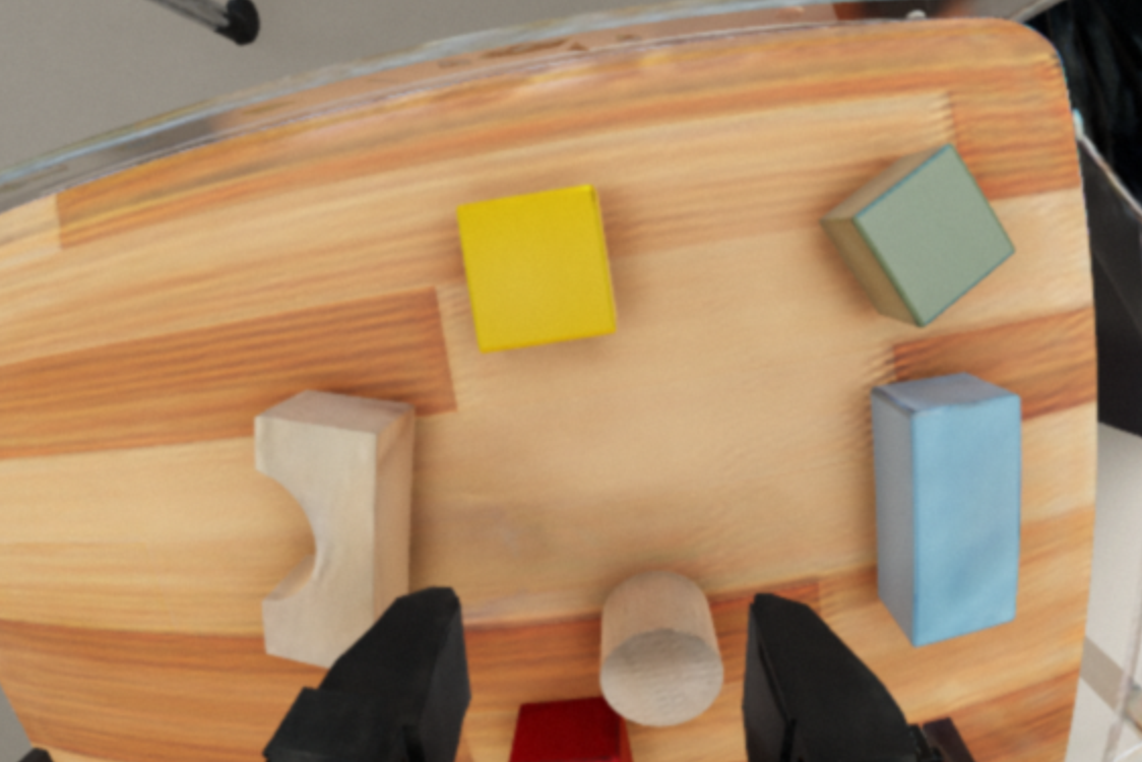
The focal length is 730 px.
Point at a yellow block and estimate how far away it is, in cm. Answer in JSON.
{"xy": [509, 252], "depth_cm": 14.5}
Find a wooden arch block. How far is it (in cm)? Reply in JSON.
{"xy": [338, 452], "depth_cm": 14.7}
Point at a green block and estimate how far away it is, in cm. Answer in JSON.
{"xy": [939, 234], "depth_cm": 14.3}
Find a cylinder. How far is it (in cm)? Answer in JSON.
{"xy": [645, 643], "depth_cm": 15.0}
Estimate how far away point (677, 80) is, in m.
0.170
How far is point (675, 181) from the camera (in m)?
0.172
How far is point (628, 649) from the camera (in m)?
0.150
